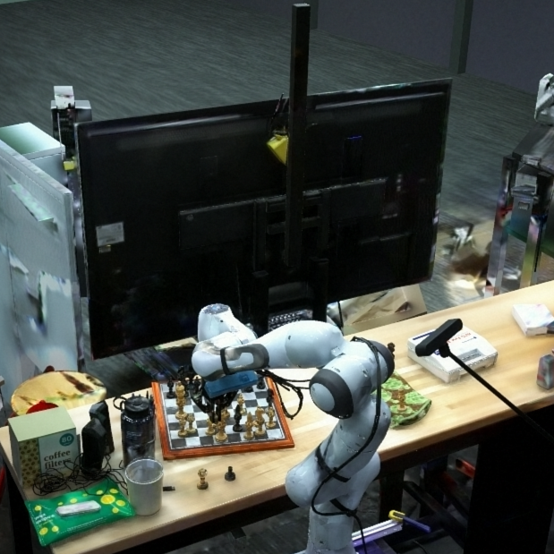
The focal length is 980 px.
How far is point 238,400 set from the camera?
2914mm

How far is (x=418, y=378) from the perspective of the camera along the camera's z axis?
317.4 centimetres

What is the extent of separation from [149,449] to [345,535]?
60.6 centimetres

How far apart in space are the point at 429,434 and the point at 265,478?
0.532m

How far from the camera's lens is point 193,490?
265.1 cm

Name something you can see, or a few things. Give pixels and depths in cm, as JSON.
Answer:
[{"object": "mottled grey block", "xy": [548, 373], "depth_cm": 310.6}, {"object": "light grey cup", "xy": [148, 502], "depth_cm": 252.1}, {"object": "dark water bottle", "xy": [132, 438], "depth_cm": 264.6}]

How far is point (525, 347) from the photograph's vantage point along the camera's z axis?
336.4 centimetres

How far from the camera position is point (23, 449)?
2.578m

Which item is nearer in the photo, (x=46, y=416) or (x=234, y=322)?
(x=234, y=322)

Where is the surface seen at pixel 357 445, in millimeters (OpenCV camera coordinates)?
(180, 376, 2189)

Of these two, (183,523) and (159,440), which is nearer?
(183,523)

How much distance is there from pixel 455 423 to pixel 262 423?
59.6 cm

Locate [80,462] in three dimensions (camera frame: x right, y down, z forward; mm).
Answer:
(-540, 511, 2704)

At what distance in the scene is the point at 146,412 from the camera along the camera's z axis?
2.631 metres

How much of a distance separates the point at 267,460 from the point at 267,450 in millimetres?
43

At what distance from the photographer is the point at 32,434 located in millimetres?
2589

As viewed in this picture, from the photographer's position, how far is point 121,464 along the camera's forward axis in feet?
8.971

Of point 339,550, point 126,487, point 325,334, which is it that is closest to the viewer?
point 325,334
